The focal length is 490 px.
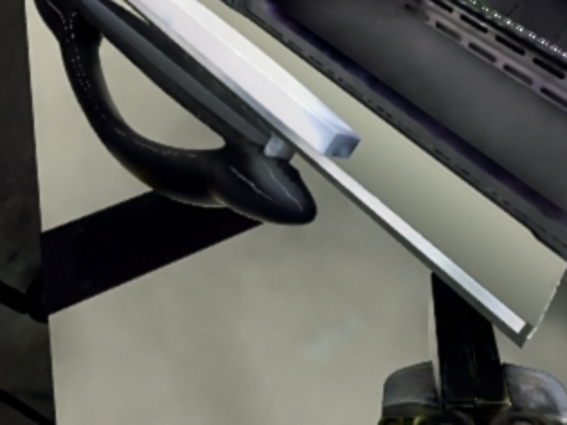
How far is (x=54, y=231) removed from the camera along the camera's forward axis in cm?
31.0

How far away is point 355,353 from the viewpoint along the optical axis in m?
0.246

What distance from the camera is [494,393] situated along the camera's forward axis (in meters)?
0.087

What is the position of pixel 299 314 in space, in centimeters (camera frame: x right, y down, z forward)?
(1.4, 4.9, 26.1)

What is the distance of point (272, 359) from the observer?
0.832 ft

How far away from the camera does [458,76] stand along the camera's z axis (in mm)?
268

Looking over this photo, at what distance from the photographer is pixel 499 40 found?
255mm

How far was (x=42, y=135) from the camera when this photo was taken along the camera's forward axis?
34.7 centimetres

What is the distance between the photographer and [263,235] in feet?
0.939

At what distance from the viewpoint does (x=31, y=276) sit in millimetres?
1207

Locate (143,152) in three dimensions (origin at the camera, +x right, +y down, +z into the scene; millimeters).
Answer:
(-34, -18, 140)
